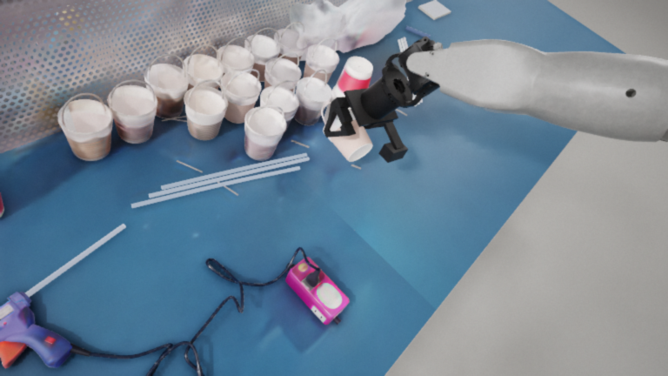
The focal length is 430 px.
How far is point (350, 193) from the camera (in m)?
0.821
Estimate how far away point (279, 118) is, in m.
0.785
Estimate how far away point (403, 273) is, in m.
0.747
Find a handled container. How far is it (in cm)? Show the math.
Pixel: (202, 120)
Edge pixels: (186, 112), (227, 106)
Apparent span = √((227 − 186)² + (112 − 106)²) = 41 px
True span ≈ 7.1 cm
Distance = focal length × true span / apparent span = 430 × 7.1 / 41 = 74.5 cm
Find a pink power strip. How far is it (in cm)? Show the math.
Pixel: (333, 304)
Edge pixels: (305, 303), (330, 279)
Apparent span = √((330 − 305)² + (303 − 279)²) = 35 px
True span ≈ 5.2 cm
Distance = focal length × true span / apparent span = 430 × 5.2 / 35 = 63.9 cm
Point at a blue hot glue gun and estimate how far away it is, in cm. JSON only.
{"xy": [23, 328], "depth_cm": 50.8}
